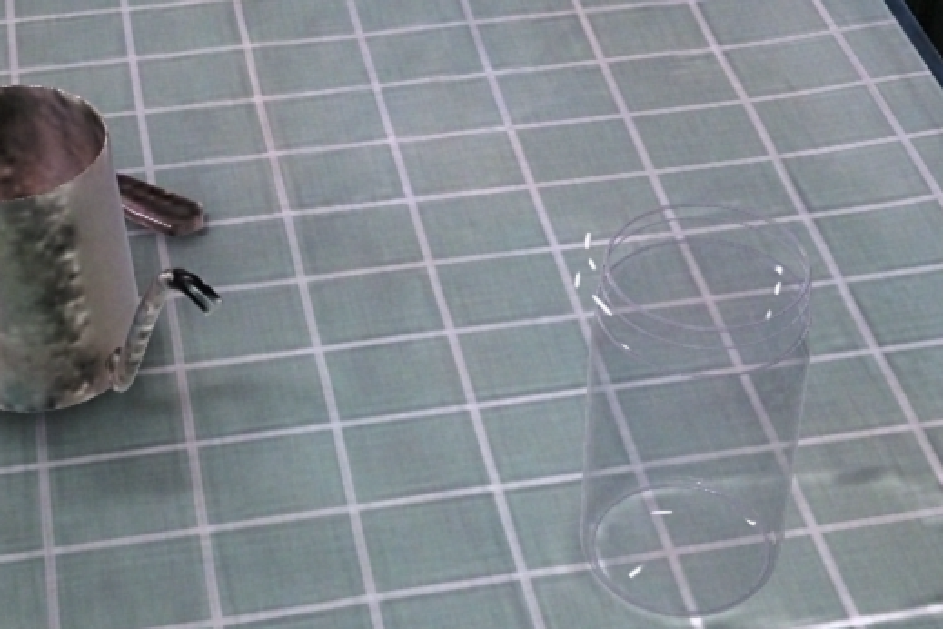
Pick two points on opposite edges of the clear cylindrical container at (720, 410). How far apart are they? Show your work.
True size ≈ 6.0 cm
Edge pixels: (586, 404), (802, 415)
Size in the image = √((802 - 586)² + (415 - 404)²) = 216 px
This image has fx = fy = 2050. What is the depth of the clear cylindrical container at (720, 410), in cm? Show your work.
Distance from the camera = focal length · true size / size in the image = 2050 · 6.0 / 216 = 56.9 cm
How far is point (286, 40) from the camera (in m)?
0.848
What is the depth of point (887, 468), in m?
0.661
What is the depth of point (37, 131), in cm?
68.1
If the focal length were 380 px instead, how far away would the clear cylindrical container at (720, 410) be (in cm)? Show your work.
Distance from the camera = focal length · true size / size in the image = 380 · 6.0 / 216 = 10.6 cm
